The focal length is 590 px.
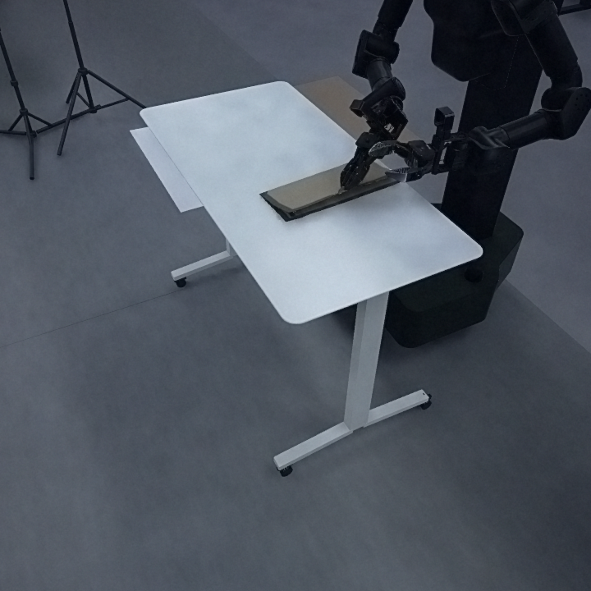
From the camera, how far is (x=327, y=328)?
2.414 meters

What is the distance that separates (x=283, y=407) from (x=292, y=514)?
0.402 m

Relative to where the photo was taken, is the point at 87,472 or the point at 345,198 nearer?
the point at 345,198

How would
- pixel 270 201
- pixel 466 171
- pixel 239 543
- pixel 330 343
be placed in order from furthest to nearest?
pixel 330 343 > pixel 466 171 > pixel 239 543 > pixel 270 201

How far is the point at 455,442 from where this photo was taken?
2035 mm

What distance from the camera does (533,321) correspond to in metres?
2.448

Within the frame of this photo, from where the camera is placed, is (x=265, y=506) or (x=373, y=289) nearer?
(x=373, y=289)

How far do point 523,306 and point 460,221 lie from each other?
56.2cm

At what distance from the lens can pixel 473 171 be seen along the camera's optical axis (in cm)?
154.1

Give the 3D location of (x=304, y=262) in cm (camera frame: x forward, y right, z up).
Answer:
(150.2, 2.4, 8.5)

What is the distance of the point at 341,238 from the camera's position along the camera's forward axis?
1.575 metres

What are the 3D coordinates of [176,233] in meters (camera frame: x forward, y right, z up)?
(2.858, -0.582, 0.302)

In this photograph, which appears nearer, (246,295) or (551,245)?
(246,295)

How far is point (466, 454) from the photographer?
2001 millimetres

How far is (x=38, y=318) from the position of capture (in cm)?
244.7

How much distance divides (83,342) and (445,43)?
1718 mm

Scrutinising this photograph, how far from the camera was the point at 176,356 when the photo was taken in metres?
2.305

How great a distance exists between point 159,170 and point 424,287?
5.906 ft

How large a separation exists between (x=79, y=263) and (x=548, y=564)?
220.2 centimetres

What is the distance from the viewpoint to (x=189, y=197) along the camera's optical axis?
10.085 ft

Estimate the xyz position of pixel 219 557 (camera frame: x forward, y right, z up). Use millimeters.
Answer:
(1754, -226, -780)

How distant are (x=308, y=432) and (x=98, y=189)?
1.849 meters

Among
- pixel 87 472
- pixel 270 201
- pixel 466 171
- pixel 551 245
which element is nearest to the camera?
pixel 270 201
